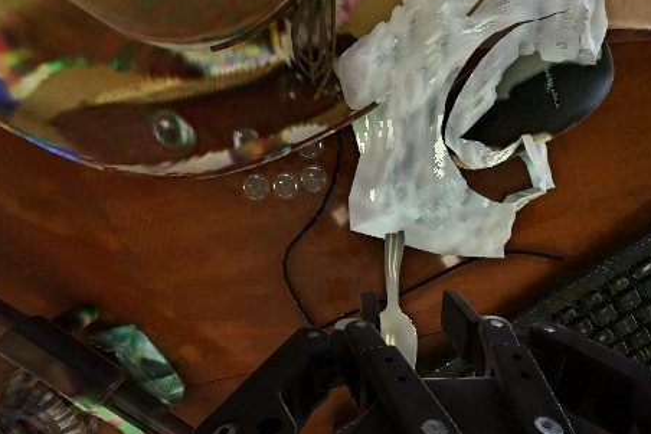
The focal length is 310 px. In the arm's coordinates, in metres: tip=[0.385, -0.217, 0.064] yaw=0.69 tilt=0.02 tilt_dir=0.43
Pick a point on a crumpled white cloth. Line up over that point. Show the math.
Crumpled white cloth: pixel (399, 140)
Spot straight below the gripper: (394, 275)
Gap right in the image ≈ -0.001 m
Gap up in the image ≈ 0.088 m
Image right, in the arm's axes = (cos(yaw), sin(yaw)) = (cos(0.69), sin(0.69)) = (0.771, 0.637)
Image up, in the arm's axes = (-sin(yaw), cos(yaw)) = (-0.637, 0.771)
Move = gap right × image right + gap up × image up = -0.001 × (0.771, 0.637) + 0.088 × (-0.637, 0.771) = (-0.057, 0.067) m
Target = tip + move = (0.385, -0.217) + (-0.057, 0.067) = (0.328, -0.150) m
Length of the move = √((-0.057)² + 0.067²) = 0.088 m
Already lined up (within 0.02 m)? 0.088 ≥ 0.02, so no
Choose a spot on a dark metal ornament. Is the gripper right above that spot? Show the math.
Dark metal ornament: pixel (32, 408)
Spot straight below the gripper: (394, 275)
Gap right in the image ≈ -0.262 m
Gap up in the image ≈ -0.093 m
Image right, in the arm's axes = (cos(yaw), sin(yaw)) = (cos(0.69), sin(0.69)) = (0.771, 0.637)
Image up, in the arm's axes = (-sin(yaw), cos(yaw)) = (-0.637, 0.771)
Move = gap right × image right + gap up × image up = -0.262 × (0.771, 0.637) + (-0.093) × (-0.637, 0.771) = (-0.143, -0.239) m
Target = tip + move = (0.385, -0.217) + (-0.143, -0.239) = (0.242, -0.456) m
Length of the move = √((-0.143)² + (-0.239)²) = 0.279 m
Lined up (within 0.02 m)? 0.279 ≥ 0.02, so no
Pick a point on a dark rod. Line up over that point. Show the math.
Dark rod: pixel (32, 352)
Spot straight below the gripper: (394, 275)
Gap right in the image ≈ -0.216 m
Gap up in the image ≈ -0.029 m
Image right, in the arm's axes = (cos(yaw), sin(yaw)) = (cos(0.69), sin(0.69)) = (0.771, 0.637)
Image up, in the arm's axes = (-sin(yaw), cos(yaw)) = (-0.637, 0.771)
Move = gap right × image right + gap up × image up = -0.216 × (0.771, 0.637) + (-0.029) × (-0.637, 0.771) = (-0.148, -0.160) m
Target = tip + move = (0.385, -0.217) + (-0.148, -0.160) = (0.237, -0.377) m
Length of the move = √((-0.148)² + (-0.160)²) = 0.218 m
Already lined up (within 0.02 m)? 0.218 ≥ 0.02, so no
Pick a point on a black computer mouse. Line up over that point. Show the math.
Black computer mouse: pixel (536, 91)
Spot straight below the gripper: (394, 275)
Gap right in the image ≈ 0.072 m
Gap up in the image ≈ 0.113 m
Image right, in the arm's axes = (cos(yaw), sin(yaw)) = (cos(0.69), sin(0.69)) = (0.771, 0.637)
Image up, in the arm's axes = (-sin(yaw), cos(yaw)) = (-0.637, 0.771)
Move = gap right × image right + gap up × image up = 0.072 × (0.771, 0.637) + 0.113 × (-0.637, 0.771) = (-0.016, 0.133) m
Target = tip + move = (0.385, -0.217) + (-0.016, 0.133) = (0.369, -0.084) m
Length of the move = √((-0.016)² + 0.133²) = 0.134 m
Already lined up (within 0.02 m)? 0.134 ≥ 0.02, so no
